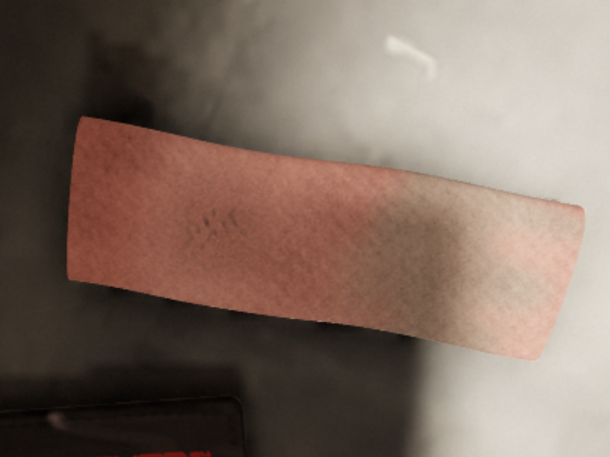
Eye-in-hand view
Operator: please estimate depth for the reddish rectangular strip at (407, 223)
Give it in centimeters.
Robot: 13.1 cm.
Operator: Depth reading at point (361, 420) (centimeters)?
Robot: 14.2 cm.
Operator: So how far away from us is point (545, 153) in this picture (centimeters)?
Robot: 13.9 cm.
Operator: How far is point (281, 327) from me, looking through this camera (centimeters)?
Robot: 13.8 cm.
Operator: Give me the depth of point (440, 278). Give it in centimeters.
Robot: 13.2 cm.
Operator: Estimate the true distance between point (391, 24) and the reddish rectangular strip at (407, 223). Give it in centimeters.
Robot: 3.4 cm.
